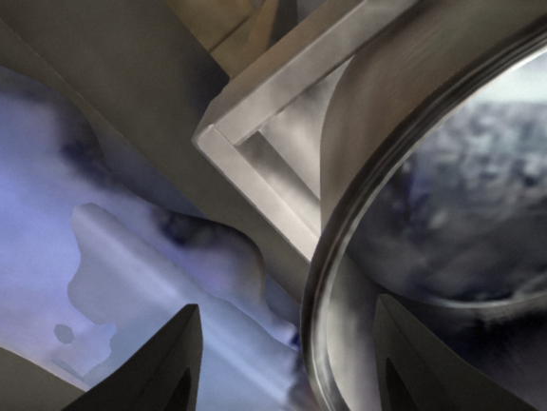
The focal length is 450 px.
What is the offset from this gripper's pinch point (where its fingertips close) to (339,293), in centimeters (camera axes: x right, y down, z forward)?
(2.0, 0.3, 4.9)

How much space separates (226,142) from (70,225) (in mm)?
66

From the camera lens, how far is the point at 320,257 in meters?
0.096

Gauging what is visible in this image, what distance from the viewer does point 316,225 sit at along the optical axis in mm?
196

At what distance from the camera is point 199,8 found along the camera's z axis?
33.93 inches

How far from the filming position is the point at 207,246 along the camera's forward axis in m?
0.198

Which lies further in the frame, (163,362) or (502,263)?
(502,263)

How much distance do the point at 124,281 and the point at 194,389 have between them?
0.089m

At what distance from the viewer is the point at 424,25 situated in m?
0.132

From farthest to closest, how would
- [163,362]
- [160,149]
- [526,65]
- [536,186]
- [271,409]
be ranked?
[160,149] → [271,409] → [536,186] → [526,65] → [163,362]

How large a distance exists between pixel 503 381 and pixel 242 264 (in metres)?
0.119

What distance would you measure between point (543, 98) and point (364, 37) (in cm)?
7.0

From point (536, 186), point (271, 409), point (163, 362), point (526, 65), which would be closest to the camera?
point (163, 362)

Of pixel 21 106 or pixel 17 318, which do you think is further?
pixel 17 318

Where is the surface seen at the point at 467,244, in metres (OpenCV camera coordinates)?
(0.084, 0.017, 0.193)

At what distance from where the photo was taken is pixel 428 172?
0.179 metres

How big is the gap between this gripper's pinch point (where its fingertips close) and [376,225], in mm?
88

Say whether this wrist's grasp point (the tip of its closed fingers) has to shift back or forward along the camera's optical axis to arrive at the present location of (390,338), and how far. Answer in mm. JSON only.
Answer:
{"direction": "back", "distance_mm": 19}

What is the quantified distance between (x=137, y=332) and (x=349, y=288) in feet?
0.311

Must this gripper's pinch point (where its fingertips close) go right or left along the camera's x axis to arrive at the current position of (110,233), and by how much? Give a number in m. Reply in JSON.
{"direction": "left", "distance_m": 0.067}

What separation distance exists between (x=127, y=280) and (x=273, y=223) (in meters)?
0.063

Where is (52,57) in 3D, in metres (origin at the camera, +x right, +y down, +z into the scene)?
(-0.111, -0.074, 0.230)

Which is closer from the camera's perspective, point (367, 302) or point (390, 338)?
point (390, 338)

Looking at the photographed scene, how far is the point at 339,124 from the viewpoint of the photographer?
14.9cm

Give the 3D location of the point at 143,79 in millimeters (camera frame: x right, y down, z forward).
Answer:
(-85, -83, 299)

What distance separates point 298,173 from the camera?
0.215 metres

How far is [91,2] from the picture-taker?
0.989 ft
